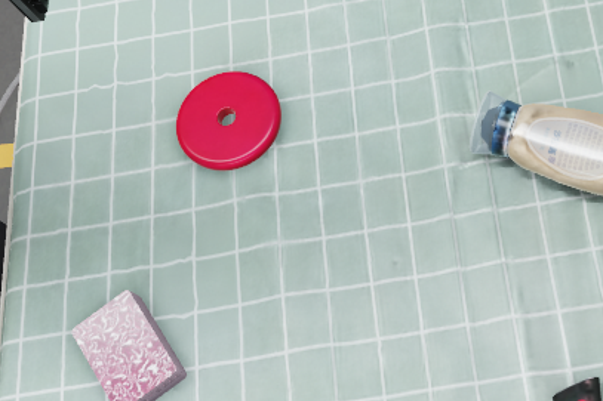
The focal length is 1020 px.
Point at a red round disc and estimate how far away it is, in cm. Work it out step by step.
Pixel: (215, 95)
Edges: (176, 120), (281, 120)
Apparent size = 281 - 176 = 105 px
Actual size ≈ 9.9 cm
Distance = focal length · actual size / apparent size = 1020 · 9.9 / 105 = 96.2 cm
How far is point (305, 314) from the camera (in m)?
0.863
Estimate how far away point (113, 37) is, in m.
1.014
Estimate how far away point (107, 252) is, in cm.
91.3
